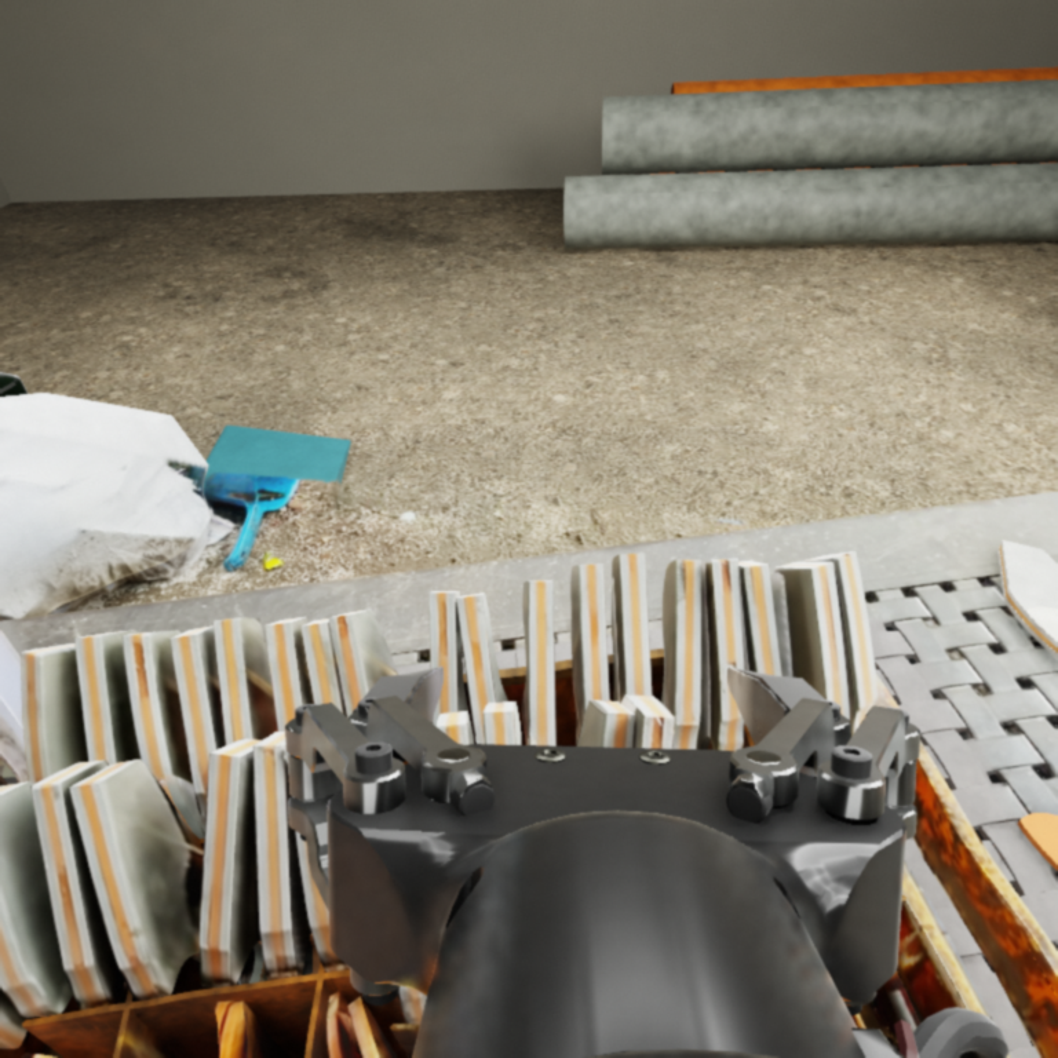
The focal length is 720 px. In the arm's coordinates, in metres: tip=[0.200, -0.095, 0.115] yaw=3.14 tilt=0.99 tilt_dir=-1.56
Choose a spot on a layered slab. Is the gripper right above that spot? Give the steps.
Layered slab: at (536, 712)
Spot straight below the gripper: (583, 839)
Offset right in the image ≈ -0.020 m
Offset up in the image ≈ 0.056 m
Image right, in the arm's axes = (cos(yaw), sin(yaw)) = (cos(3.14), sin(3.14)) = (-1.000, 0.002)
Image up, in the arm's axes = (-sin(yaw), cos(yaw)) = (-0.002, -1.000)
Move = offset right · image right + offset up · image up = -0.020 · (-1.000, 0.002) + 0.056 · (-0.002, -1.000) = (0.020, -0.056) m
New position = tip + move = (0.200, -0.095) + (0.020, -0.056) = (0.220, -0.151) m
Length of the move = √(0.020² + (-0.056)²) = 0.059 m
Lined up (within 0.02 m)? 0.059 ≥ 0.02, so no
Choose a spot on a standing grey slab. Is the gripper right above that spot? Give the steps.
Standing grey slab: at (138, 831)
Spot straight below the gripper: (583, 839)
Offset right in the image ≈ -0.177 m
Offset up in the image ≈ -0.010 m
Image right, in the arm's axes = (cos(yaw), sin(yaw)) = (cos(3.14), sin(3.14)) = (-1.000, 0.002)
Image up, in the arm's axes = (-sin(yaw), cos(yaw)) = (-0.002, -1.000)
Move = offset right · image right + offset up · image up = -0.177 · (-1.000, 0.002) + (-0.010) · (-0.002, -1.000) = (0.177, 0.010) m
New position = tip + move = (0.200, -0.095) + (0.177, 0.010) = (0.377, -0.085) m
Length of the move = √(0.177² + 0.010²) = 0.177 m
Lined up (within 0.02 m)? 0.177 ≥ 0.02, so no
